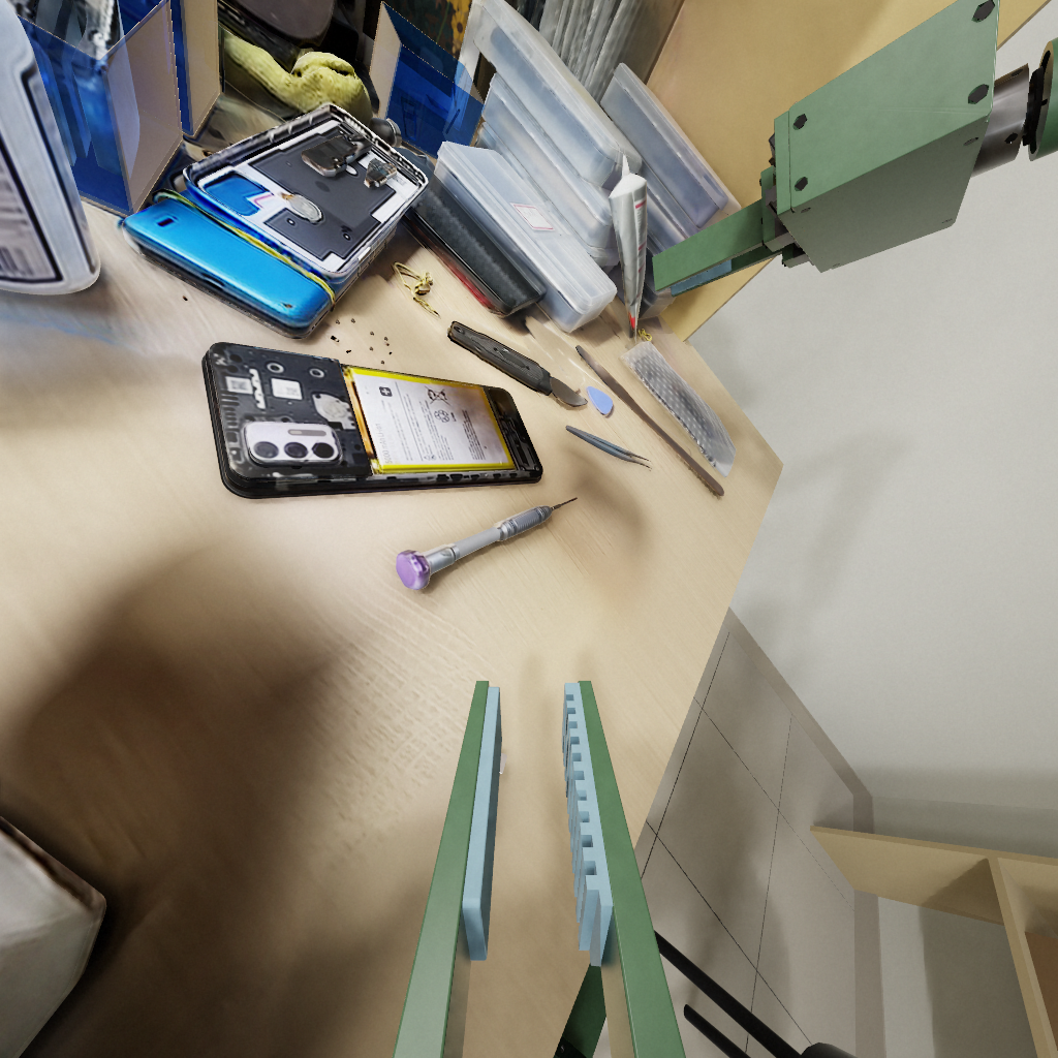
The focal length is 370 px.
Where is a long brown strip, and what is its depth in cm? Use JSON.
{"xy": [632, 404], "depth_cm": 37.5}
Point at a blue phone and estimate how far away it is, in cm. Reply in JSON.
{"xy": [280, 286], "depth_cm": 19.0}
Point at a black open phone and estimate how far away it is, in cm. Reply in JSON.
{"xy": [434, 421], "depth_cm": 20.9}
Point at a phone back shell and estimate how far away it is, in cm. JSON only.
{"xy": [334, 207], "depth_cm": 23.3}
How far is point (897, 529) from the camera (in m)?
1.203
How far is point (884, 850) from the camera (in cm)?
126.7
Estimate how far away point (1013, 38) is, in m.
0.762
